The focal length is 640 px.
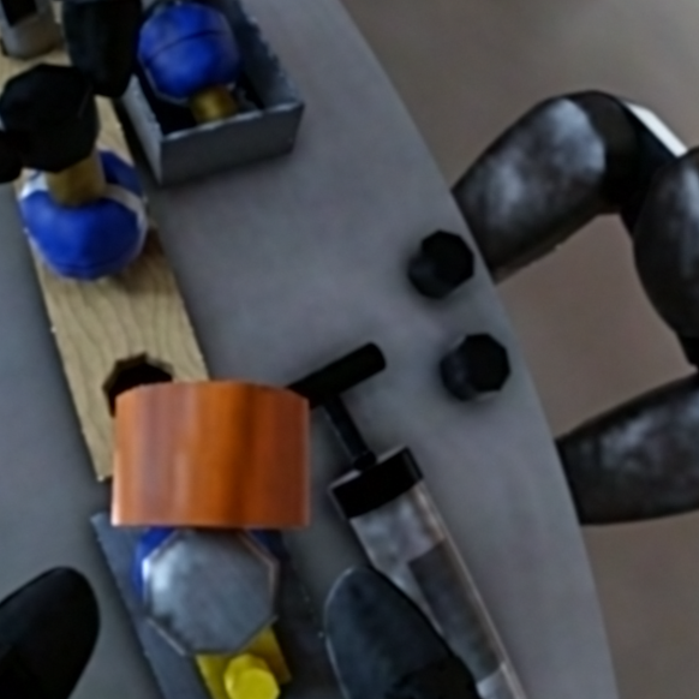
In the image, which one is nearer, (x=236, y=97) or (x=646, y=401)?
(x=236, y=97)

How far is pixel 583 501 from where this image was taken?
489mm

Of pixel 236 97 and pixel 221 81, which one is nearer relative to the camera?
pixel 221 81

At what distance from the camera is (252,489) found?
0.13 meters

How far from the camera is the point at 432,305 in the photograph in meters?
0.32

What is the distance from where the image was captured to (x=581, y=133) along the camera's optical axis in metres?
0.43

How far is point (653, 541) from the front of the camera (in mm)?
1162

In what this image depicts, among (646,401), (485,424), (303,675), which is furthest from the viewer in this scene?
(646,401)

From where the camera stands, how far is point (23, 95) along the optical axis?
157 mm

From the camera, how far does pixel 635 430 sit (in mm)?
442

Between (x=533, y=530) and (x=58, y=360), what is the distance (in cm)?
24.0

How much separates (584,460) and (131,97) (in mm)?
406

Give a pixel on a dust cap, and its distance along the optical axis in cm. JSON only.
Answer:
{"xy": [430, 268], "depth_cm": 29.8}

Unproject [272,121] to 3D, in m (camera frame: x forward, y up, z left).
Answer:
(0.286, 0.107, 0.032)

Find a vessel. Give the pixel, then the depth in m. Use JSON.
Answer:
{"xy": [95, 197], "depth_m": 0.212}

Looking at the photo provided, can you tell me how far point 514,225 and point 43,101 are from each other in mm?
402

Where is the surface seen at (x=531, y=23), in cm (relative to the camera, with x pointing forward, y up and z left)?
(148.8, 85.0, -50.0)

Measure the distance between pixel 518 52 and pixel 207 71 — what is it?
1.39 m

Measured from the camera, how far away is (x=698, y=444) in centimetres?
40.3
